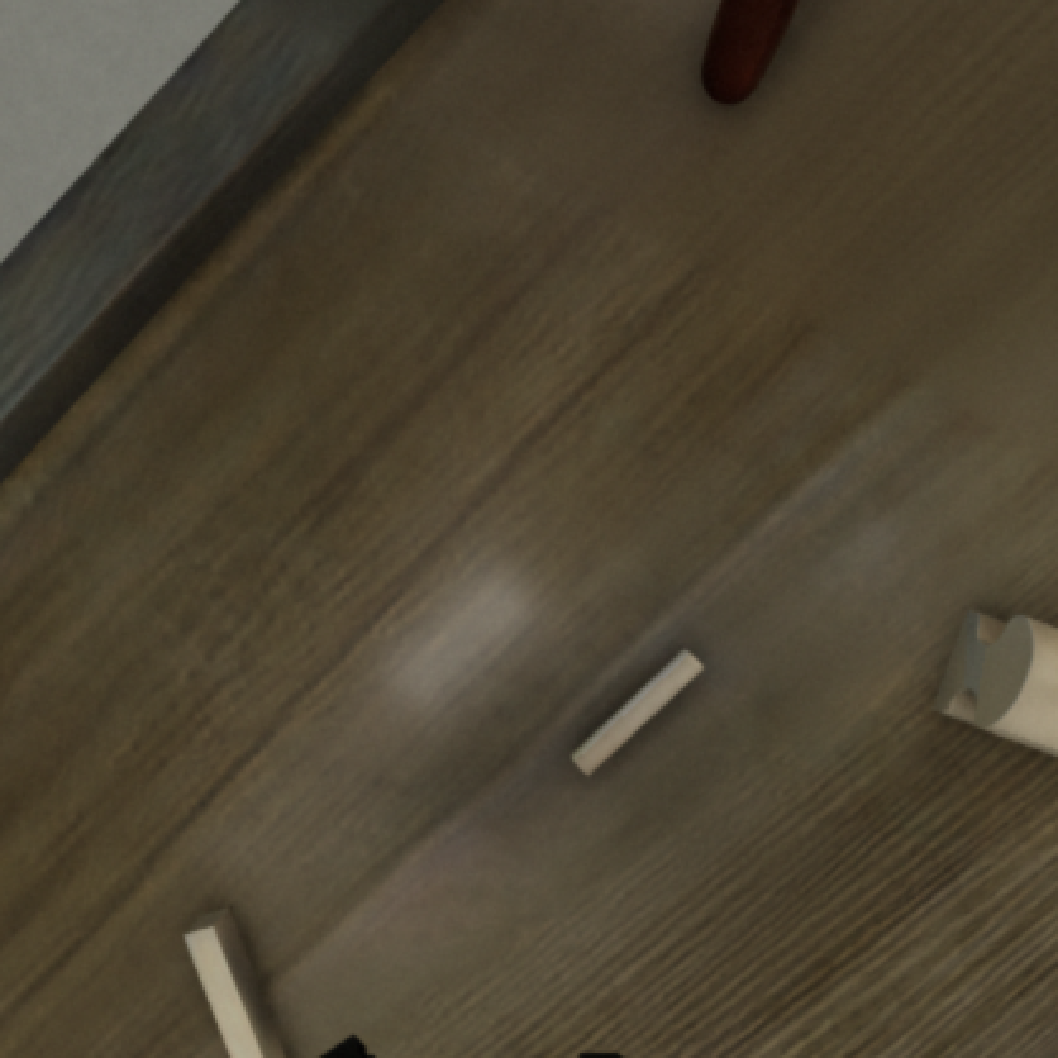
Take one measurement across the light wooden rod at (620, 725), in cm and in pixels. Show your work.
Physical size ≈ 4.8 cm
Edge pixels: (577, 766), (694, 658)
Apparent size = √((694 - 577)² + (766 - 658)²) = 159 px
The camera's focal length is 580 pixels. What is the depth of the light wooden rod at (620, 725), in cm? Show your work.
Depth = focal length · physical size / apparent size = 580 · 4.8 / 159 = 17.5 cm
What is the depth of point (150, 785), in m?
0.19
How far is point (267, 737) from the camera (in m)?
0.18
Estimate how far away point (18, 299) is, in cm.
17.2
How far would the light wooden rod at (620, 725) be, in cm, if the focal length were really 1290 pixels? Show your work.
Depth = focal length · physical size / apparent size = 1290 · 4.8 / 159 = 38.9 cm
